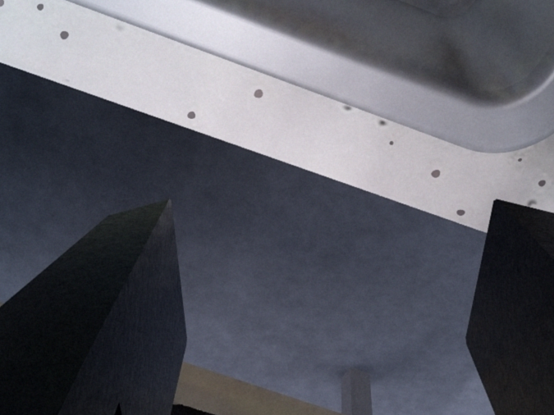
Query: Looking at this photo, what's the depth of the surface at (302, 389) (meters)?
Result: 1.011
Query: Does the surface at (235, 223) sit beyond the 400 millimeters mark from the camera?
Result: Yes.
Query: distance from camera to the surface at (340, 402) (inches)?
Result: 40.2
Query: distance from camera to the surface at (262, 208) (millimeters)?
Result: 793
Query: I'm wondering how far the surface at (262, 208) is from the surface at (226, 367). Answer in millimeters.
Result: 376
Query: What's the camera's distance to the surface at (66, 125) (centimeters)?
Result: 74.8
